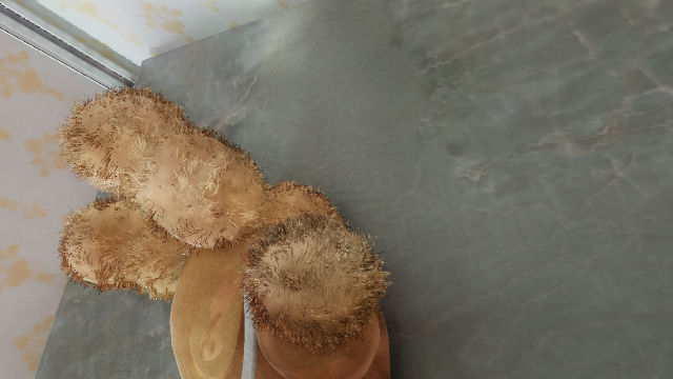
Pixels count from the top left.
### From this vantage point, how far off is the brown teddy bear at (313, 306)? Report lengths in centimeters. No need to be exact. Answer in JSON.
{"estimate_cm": 12}

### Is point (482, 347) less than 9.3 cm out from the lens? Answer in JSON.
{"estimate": false}

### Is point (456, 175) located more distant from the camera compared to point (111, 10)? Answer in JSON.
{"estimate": false}

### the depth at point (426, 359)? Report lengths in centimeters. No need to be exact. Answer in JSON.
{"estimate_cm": 21}

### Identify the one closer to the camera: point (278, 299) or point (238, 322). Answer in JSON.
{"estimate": "point (278, 299)"}

